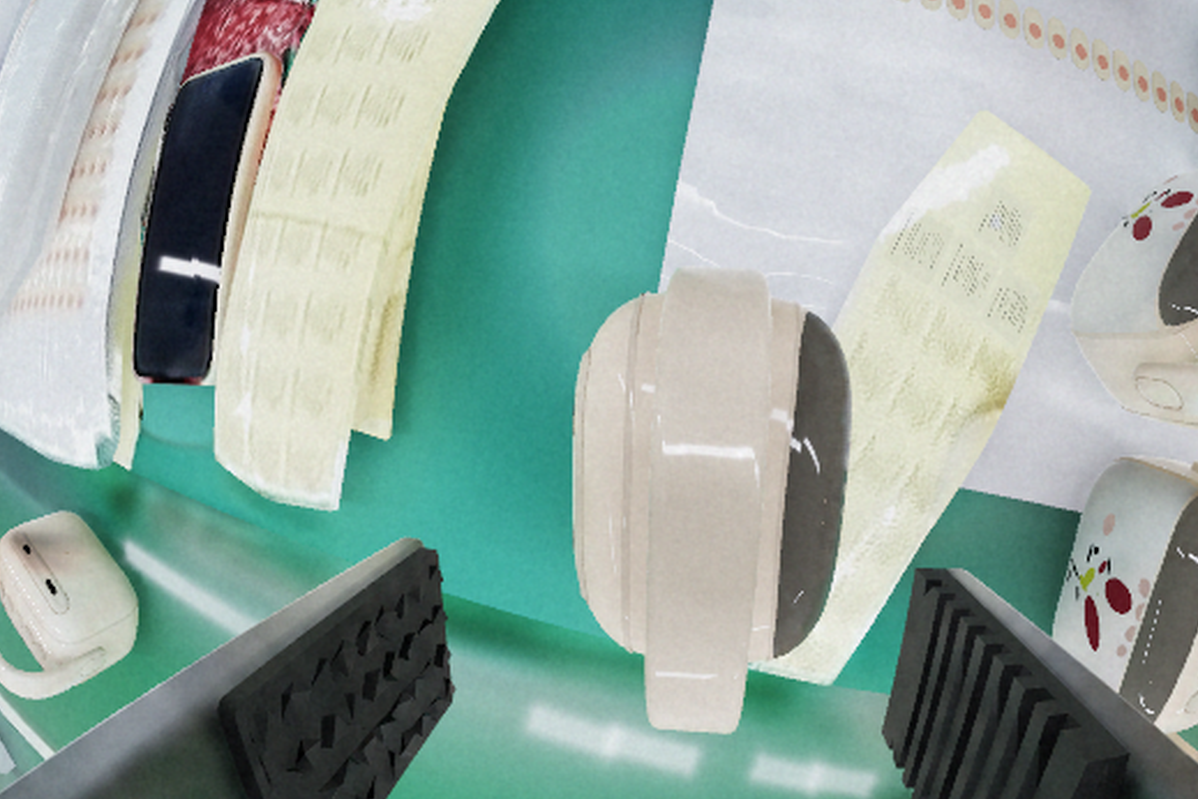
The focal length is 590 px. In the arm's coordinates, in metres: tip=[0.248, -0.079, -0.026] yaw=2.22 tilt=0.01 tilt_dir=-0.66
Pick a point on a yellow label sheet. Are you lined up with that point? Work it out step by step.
Yellow label sheet: at (915, 465)
Spot straight below the gripper: (687, 555)
Gap right in the picture ≈ 0.084 m
Gap up in the picture ≈ -0.001 m
Picture right, in the arm's axes = (cos(yaw), sin(yaw)) = (cos(2.22), sin(2.22)) = (-0.605, 0.797)
Picture up, in the arm's axes = (-sin(yaw), cos(yaw)) = (-0.797, -0.605)
Move = gap right * picture right + gap up * picture up = 0.084 * (-0.605, 0.797) + (-0.001) * (-0.797, -0.605) = (-0.050, 0.068) m
Goal = tip + move = (0.248, -0.079) + (-0.050, 0.068) = (0.198, -0.011) m
Length of the move = sqrt((-0.050)^2 + 0.068^2) = 0.084 m
Lined up (within 0.02 m)? 0.084 >= 0.02, so no
